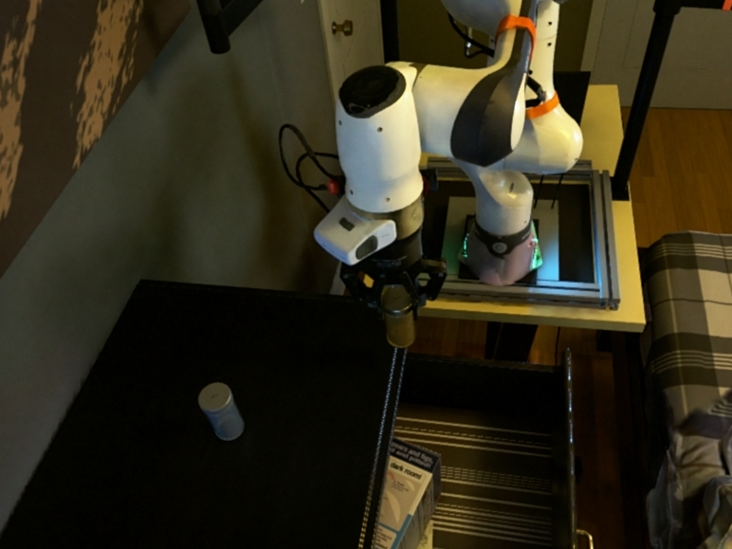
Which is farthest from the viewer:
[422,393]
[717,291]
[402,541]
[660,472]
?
[717,291]

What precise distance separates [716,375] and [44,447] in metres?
1.454

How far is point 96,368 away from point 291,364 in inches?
12.50

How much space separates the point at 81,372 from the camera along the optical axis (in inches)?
39.23

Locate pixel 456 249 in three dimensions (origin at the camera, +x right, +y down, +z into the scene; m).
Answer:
(0.209, -0.057, 1.492)

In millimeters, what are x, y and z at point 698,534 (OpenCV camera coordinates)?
(681, 533, 1316)

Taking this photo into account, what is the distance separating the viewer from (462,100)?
0.674 m

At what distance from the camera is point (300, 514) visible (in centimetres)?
82.5

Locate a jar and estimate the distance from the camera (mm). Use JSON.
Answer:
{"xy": [225, 423], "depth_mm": 866}

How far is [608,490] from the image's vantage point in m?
2.006

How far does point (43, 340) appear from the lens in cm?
90.5

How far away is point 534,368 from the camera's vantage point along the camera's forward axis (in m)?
1.006

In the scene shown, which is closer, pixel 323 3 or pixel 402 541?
pixel 402 541

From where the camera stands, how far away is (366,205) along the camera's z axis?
2.297 ft

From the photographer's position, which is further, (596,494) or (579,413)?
(579,413)

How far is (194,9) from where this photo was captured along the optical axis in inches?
50.11

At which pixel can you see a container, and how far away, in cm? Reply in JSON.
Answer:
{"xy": [405, 329], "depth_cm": 89.0}

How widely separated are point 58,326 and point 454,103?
0.656 meters

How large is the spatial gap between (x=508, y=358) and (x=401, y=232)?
979mm
